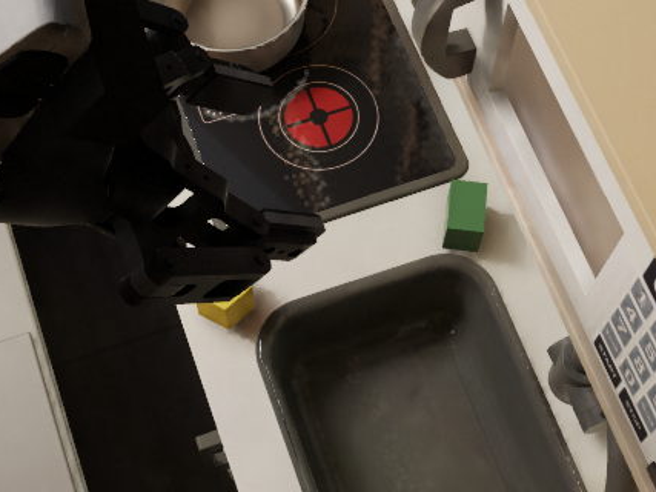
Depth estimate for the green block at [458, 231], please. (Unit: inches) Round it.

35

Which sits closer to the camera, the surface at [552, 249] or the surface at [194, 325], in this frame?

surface at [552, 249]

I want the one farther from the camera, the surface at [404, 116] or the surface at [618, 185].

surface at [404, 116]

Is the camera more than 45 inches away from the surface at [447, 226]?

no

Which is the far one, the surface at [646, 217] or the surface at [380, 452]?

surface at [380, 452]

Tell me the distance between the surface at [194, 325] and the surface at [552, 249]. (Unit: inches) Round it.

14

